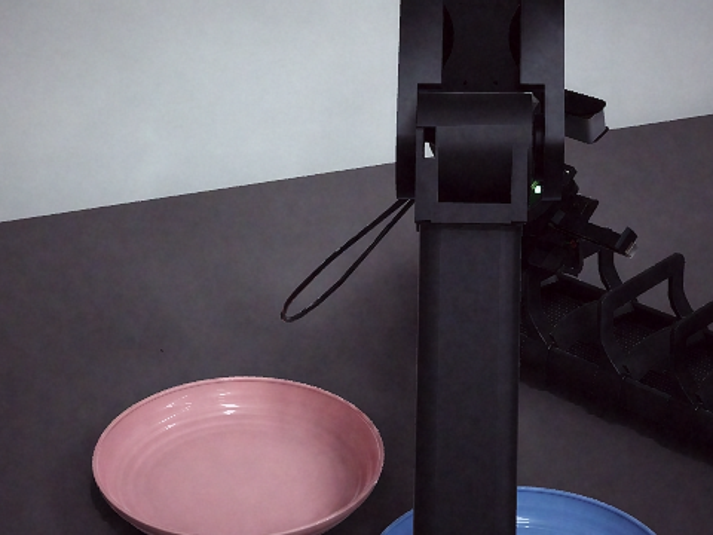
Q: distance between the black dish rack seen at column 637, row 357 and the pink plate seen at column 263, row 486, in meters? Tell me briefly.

I'd say 0.29 m.

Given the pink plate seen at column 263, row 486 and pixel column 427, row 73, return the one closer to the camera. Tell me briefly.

Pixel column 427, row 73 sits closer.

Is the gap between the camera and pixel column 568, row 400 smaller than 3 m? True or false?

True

